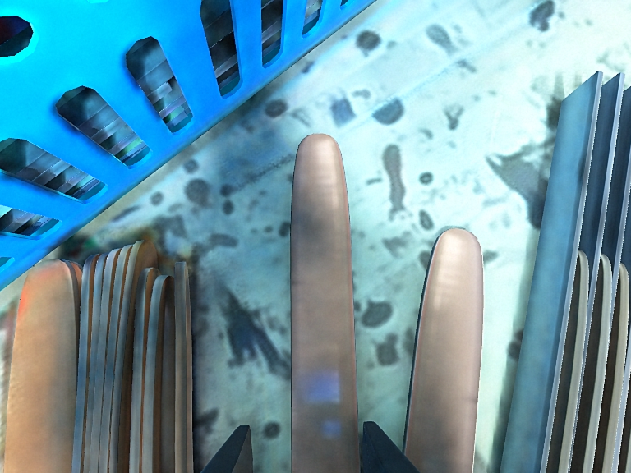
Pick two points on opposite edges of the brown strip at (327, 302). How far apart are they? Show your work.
True size ≈ 2.1 cm
Endpoints: (290, 303), (353, 302)
Size in the image = √((353 - 290)² + (303 - 302)²) = 63 px
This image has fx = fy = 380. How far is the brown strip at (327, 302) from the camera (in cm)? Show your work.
Distance from the camera = focal length · true size / size in the image = 380 · 2.1 / 63 = 12.7 cm
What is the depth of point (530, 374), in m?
0.117
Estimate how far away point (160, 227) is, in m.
0.137
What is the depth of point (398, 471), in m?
0.073
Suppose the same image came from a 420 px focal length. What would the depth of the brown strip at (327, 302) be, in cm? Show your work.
Distance from the camera = focal length · true size / size in the image = 420 · 2.1 / 63 = 14.0 cm
